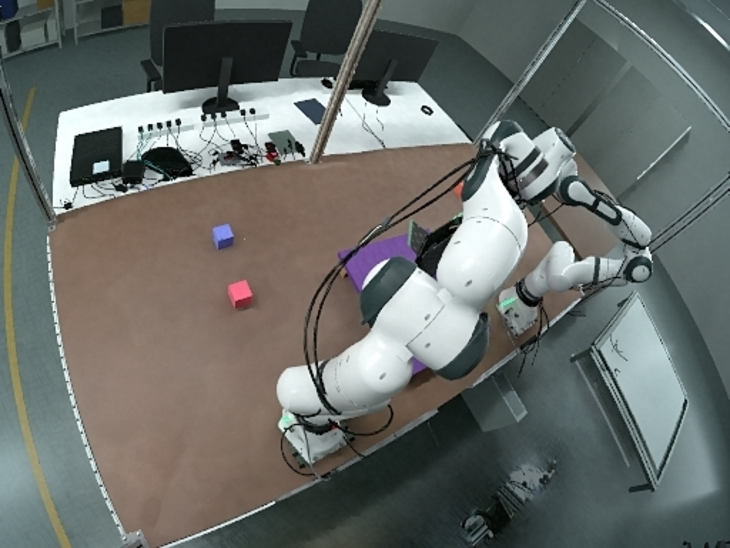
Distance of the point at <156, 174> relative to the pinkish-red block at <241, 294>? In feet, please.

2.3 feet

closer one? the pinkish-red block at <241, 294> / the point at <439, 153>

The pinkish-red block at <241, 294>

How much is the distance from the point at <221, 313> to the point at <439, 153>? In feet, please.

5.0 feet

What depth does the camera see the point at <156, 174> at? In feet, please.

4.2 feet

quick check: the point at <389, 523> or the point at <578, 190> closer to cam?

The point at <578, 190>

Which has the larger depth value, the point at <221, 313> or the point at <422, 428>?

The point at <422, 428>

